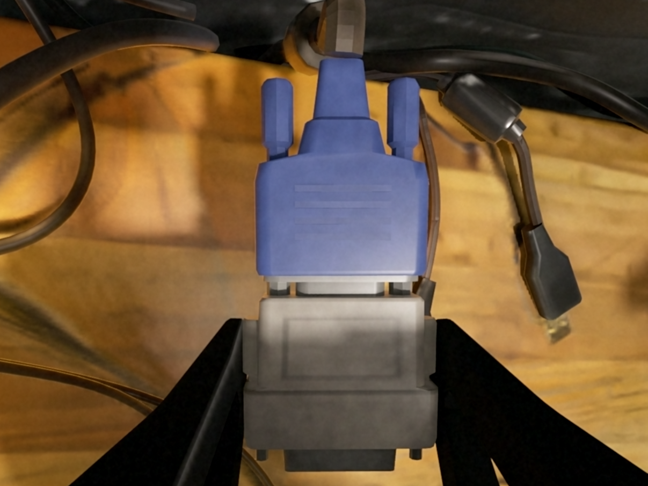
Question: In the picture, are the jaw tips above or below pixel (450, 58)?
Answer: Below.

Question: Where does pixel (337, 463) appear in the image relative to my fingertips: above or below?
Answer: Below.

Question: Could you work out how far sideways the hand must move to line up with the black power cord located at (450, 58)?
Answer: Right 4.4 cm.

